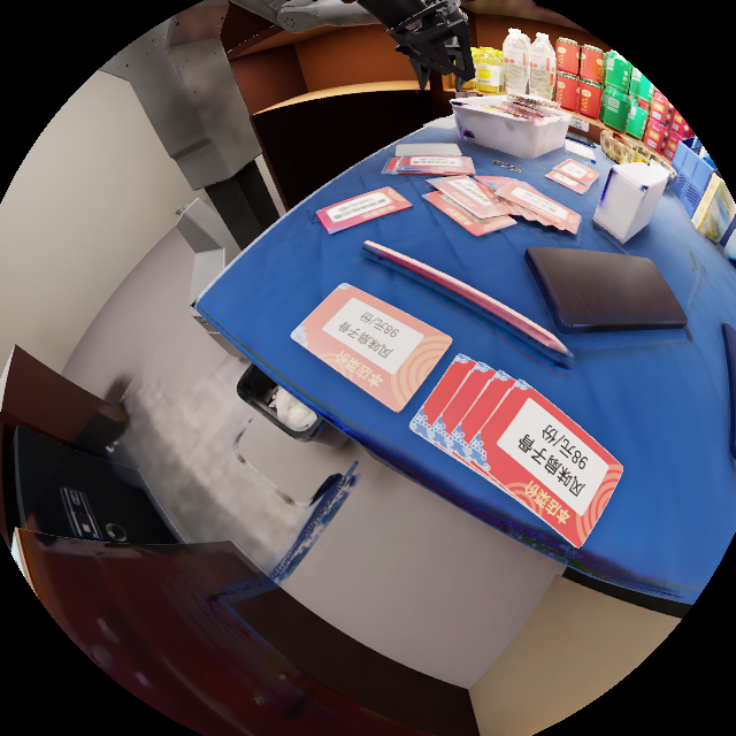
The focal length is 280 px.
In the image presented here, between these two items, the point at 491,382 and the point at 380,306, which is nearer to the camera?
the point at 491,382

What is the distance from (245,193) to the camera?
1.911 ft

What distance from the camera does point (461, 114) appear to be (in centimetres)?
28.1

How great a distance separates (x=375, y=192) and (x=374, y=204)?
27 millimetres

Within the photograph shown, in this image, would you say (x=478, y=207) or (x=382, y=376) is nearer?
(x=382, y=376)

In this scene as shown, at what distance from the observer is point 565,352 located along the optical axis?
0.14 m

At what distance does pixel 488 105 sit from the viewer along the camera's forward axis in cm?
31.4

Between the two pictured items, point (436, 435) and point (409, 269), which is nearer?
point (436, 435)

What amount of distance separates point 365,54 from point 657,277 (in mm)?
1380

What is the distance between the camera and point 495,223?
0.680 feet

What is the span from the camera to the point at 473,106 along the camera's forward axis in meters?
0.25

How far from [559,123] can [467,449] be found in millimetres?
525

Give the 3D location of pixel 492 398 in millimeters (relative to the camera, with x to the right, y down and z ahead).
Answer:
(68, 17, 139)

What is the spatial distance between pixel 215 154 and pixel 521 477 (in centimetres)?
76.6

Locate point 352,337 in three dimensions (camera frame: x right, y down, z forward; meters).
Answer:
(-0.010, -0.019, 0.173)

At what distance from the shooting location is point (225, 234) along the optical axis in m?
0.79

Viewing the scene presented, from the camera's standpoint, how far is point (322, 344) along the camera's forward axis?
175 mm
